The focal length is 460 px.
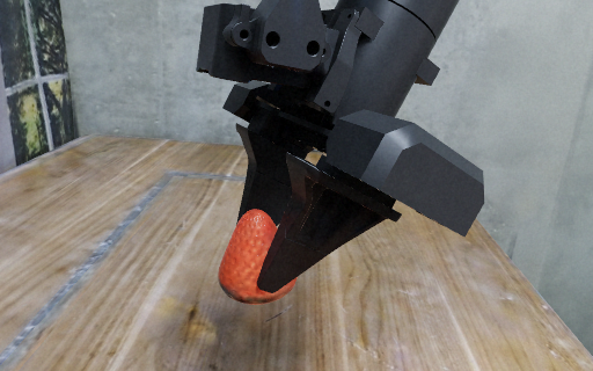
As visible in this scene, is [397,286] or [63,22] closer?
[397,286]

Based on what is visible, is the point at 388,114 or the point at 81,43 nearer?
the point at 388,114

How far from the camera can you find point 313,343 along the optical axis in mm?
386

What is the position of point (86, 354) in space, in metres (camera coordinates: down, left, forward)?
(0.131, 0.163, 0.356)

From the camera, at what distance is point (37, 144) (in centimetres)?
86.5

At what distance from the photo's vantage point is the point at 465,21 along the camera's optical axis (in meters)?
0.893

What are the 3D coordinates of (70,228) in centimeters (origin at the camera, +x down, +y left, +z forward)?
(5.3, 27.5, 55.6)

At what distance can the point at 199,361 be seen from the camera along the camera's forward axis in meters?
0.357

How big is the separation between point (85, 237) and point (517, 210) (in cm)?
86.6

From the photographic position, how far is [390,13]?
0.220 meters

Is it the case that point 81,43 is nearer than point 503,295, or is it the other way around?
point 503,295

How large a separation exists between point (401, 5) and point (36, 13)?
2.768 feet

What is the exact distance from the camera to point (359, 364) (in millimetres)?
366

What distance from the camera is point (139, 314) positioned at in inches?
16.02

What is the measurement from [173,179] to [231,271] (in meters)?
0.539

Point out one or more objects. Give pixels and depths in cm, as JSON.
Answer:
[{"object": "red fruit", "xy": [253, 249], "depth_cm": 24.1}]

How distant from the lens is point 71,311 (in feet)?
1.328

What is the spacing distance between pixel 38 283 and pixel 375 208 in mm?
376
